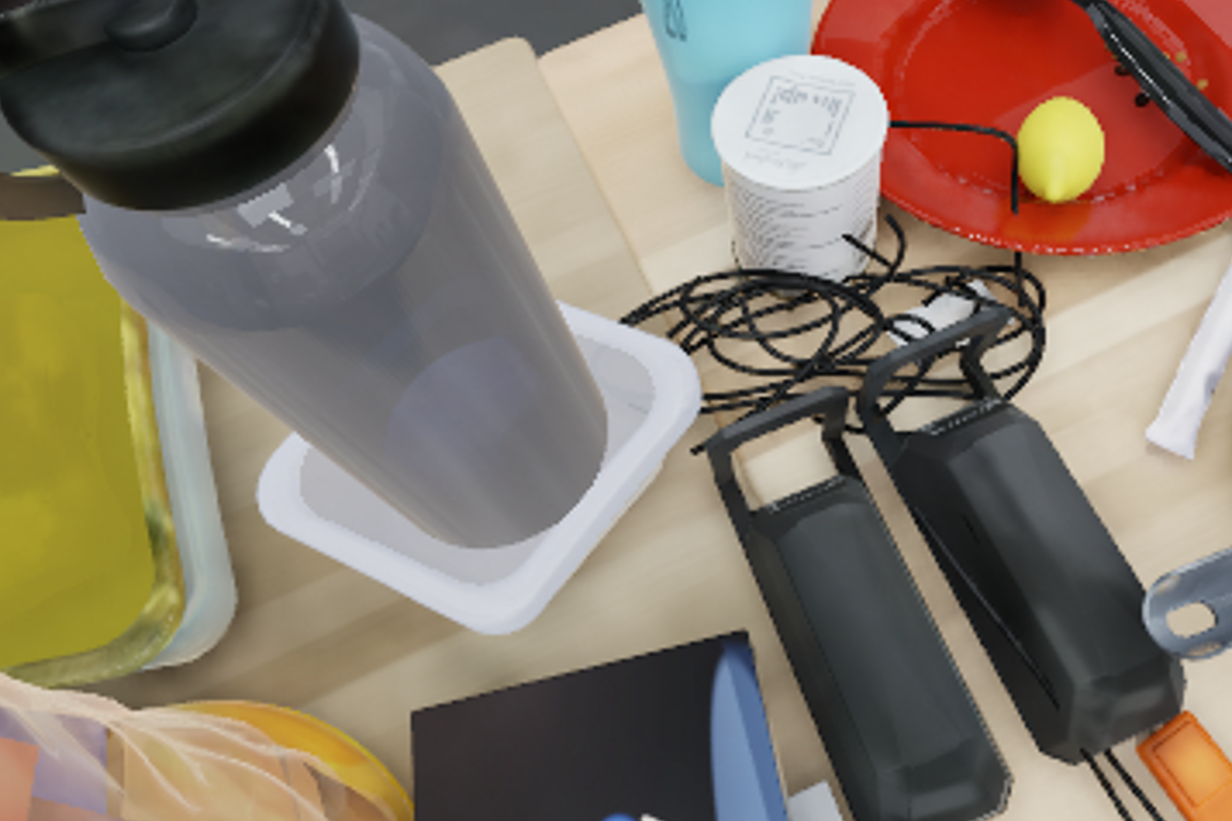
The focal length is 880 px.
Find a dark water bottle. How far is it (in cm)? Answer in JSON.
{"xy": [357, 288], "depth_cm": 19.4}
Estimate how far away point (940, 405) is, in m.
0.415
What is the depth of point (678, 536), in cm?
40.0
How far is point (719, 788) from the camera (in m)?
0.296
